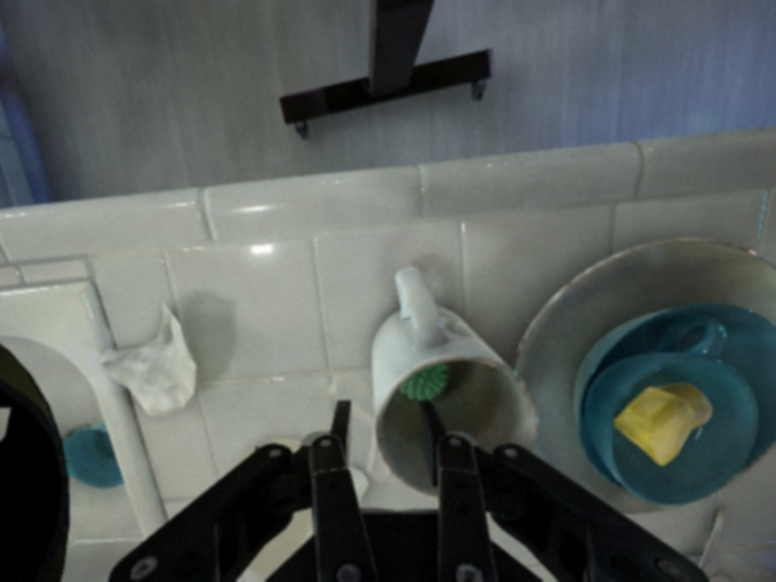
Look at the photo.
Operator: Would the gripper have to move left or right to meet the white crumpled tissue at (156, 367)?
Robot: Hmm, left.
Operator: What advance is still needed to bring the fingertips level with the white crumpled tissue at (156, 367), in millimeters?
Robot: Still 74 mm.
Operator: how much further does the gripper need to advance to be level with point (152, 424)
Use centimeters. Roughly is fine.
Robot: Roughly 10 cm ahead of the tips.
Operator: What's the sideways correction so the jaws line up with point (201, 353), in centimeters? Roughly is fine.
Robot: I'd say 14 cm to the left.
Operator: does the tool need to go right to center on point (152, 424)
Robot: nope
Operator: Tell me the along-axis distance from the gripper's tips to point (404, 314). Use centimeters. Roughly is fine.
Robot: Roughly 6 cm.
